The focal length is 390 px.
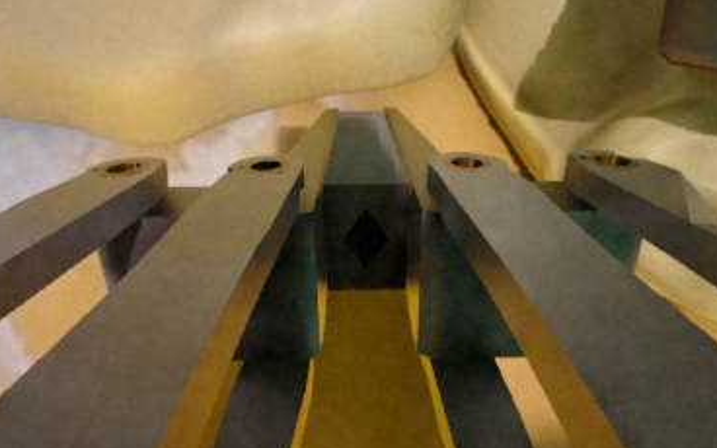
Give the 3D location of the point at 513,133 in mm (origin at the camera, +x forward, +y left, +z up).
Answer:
(119, -49, 30)

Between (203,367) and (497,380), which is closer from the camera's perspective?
(203,367)

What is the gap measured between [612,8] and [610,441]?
0.120 m

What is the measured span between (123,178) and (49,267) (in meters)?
0.015

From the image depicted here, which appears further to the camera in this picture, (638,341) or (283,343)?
(283,343)

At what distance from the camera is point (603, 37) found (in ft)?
0.321

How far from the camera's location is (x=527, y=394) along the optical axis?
128 millimetres

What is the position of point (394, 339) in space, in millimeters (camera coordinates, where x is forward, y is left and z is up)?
(128, -11, -34)

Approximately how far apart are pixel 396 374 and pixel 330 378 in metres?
0.020

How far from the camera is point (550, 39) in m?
0.103

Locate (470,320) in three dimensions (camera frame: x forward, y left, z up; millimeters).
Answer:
(54, -15, -12)

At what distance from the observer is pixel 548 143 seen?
0.358 feet

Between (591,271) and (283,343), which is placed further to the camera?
(283,343)

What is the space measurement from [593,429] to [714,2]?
79mm

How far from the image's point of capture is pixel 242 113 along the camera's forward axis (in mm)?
126

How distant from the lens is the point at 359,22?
108mm

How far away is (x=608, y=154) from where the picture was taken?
5.1 centimetres

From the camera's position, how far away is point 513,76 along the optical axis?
4.48 inches

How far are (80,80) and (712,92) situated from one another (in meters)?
0.169

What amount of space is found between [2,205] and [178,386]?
0.513ft

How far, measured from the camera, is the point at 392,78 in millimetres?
124
